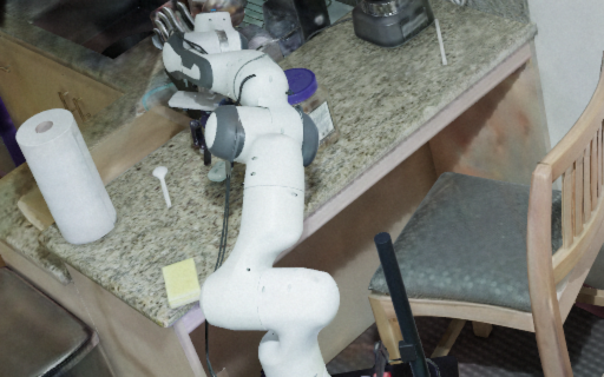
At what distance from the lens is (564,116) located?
10.270 feet

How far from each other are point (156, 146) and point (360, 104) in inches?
22.74

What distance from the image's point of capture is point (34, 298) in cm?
316.8

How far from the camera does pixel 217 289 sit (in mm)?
2171

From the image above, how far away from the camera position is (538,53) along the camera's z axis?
10.051 feet

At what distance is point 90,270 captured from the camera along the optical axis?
2678 millimetres

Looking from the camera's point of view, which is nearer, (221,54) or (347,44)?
(221,54)

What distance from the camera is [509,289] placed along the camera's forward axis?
2.799 m

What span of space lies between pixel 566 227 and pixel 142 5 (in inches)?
80.88

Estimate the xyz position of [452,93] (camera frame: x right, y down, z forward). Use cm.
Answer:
(35.1, -22.1, 287.4)

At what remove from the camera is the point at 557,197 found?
2.996 m

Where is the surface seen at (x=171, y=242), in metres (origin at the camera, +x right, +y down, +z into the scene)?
(-0.283, 0.117, 2.679)

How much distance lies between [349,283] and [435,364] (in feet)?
3.553

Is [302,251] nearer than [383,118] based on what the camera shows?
No

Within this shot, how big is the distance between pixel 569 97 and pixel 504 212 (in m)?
0.352

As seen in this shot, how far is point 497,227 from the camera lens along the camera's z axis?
2933 mm

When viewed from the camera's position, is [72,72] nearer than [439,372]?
No
